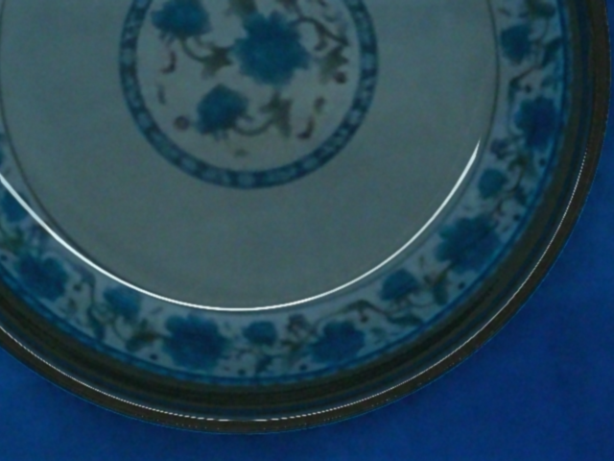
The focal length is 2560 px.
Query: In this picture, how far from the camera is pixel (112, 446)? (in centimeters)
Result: ~54.2 centimeters
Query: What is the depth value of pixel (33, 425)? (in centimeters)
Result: ~54.1 centimeters
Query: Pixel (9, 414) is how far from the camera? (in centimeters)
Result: ~54.1 centimeters
